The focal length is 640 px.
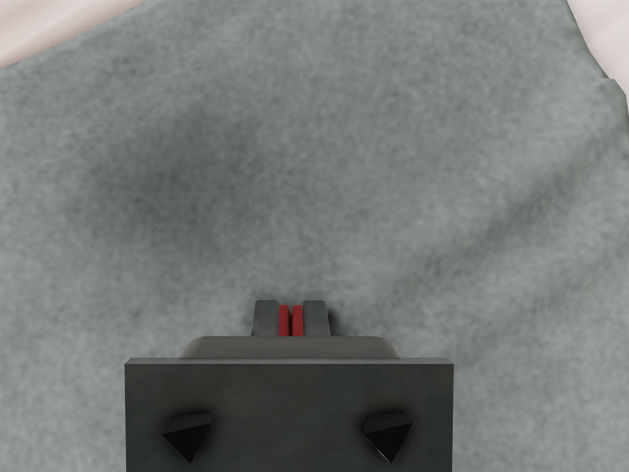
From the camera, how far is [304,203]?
155mm

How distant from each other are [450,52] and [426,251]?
49 millimetres

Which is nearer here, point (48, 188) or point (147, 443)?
point (147, 443)

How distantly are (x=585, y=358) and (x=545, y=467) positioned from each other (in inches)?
1.07

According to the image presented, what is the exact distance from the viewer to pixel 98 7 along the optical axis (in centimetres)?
16.7

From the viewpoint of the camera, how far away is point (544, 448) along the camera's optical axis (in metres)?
0.152

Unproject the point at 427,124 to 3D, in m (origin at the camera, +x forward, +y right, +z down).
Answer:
(0.157, 0.027, -0.027)

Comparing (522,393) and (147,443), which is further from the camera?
(522,393)

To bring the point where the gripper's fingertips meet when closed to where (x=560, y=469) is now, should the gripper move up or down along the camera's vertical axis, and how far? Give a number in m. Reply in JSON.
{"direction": "down", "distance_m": 0.032}

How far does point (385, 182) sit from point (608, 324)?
63 mm

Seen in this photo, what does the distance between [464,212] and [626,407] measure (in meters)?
0.060

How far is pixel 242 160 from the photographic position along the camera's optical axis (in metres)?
0.155

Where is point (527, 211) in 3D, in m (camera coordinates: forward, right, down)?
(0.154, 0.050, -0.006)

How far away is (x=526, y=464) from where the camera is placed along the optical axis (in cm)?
15.2

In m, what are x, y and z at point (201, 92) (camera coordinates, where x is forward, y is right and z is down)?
(0.156, -0.028, -0.035)

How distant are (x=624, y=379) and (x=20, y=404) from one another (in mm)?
142

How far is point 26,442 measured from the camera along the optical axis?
148 mm

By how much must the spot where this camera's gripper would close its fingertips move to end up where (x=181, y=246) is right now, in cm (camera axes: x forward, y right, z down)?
(0.3, -2.6, -2.0)

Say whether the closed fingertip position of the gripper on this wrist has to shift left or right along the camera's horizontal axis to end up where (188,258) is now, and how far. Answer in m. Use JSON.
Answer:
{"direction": "left", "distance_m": 0.025}

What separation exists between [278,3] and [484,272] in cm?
8.2

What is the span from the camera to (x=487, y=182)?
0.508 feet

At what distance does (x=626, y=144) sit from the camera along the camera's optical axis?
15.7 cm

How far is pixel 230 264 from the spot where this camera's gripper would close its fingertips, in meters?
0.022

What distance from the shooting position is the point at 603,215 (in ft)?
0.510
